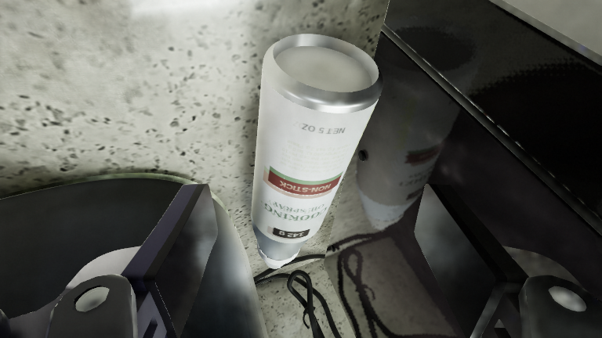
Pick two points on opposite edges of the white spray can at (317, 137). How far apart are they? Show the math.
Real size ≈ 12.1 cm
Edges: (310, 237), (325, 36)
Size in pixels = √((325 - 310)² + (237 - 36)²) = 202 px
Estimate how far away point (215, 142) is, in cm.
17.1
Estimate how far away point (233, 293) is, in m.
0.164
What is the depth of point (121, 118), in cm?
13.7
